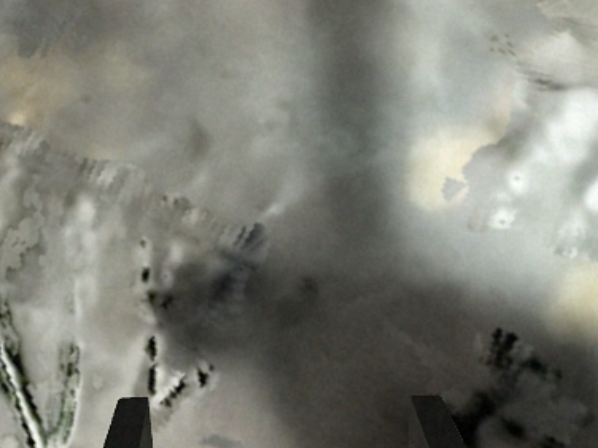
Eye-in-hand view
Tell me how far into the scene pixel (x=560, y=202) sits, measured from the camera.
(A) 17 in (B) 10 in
B

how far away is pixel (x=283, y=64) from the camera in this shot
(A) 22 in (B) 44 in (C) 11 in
C

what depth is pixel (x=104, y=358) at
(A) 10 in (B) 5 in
A

